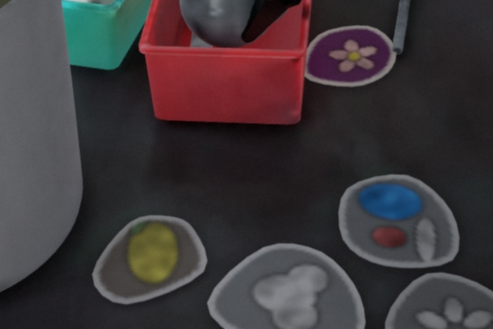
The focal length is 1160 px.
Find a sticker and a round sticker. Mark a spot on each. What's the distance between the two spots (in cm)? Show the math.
Sticker: at (371, 220), depth ≈ 59.5 cm
Round sticker: at (151, 243), depth ≈ 59.1 cm
Gap across the image ≈ 11.3 cm
Depth gap = 59.5 − 59.1 = 0.4 cm
Distance = √(gap across the image² + depth gap²) = √(11.3² + 0.4²) = 11.3 cm
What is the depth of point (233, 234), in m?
0.595
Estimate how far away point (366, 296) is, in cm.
55.7
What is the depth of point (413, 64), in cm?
70.2
